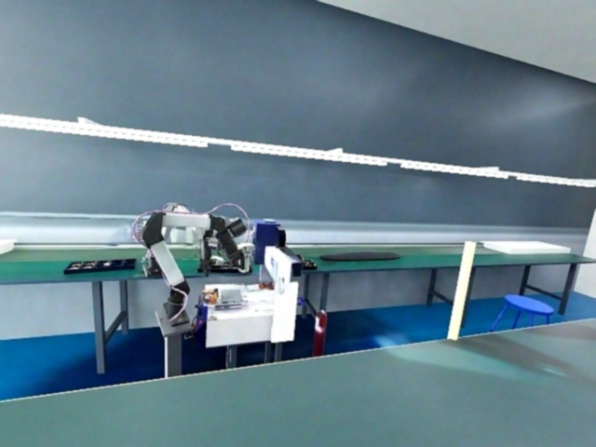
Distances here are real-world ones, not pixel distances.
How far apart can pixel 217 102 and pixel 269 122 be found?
44.7cm

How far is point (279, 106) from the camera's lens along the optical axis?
2231mm

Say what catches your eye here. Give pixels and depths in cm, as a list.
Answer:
- black tray (131, 263): 169.2 cm

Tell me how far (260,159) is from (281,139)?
0.878 ft

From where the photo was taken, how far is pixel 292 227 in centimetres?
246.6

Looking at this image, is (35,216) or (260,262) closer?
(260,262)

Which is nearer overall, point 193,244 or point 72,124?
point 72,124

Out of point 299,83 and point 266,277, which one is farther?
point 299,83

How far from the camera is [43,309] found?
6.567ft

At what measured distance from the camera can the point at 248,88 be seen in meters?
2.134

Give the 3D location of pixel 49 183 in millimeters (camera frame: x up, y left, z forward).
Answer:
(290, 1818, 1871)

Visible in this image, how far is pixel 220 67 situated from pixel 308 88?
0.754 m

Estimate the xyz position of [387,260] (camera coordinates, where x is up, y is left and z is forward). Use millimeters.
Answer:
(-328, -800, 2276)

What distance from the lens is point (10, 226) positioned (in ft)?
6.075

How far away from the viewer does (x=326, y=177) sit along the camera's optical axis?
2471 millimetres

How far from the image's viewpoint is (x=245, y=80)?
2117mm

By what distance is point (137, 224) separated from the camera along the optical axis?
2.051 metres

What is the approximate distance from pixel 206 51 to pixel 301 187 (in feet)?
4.338
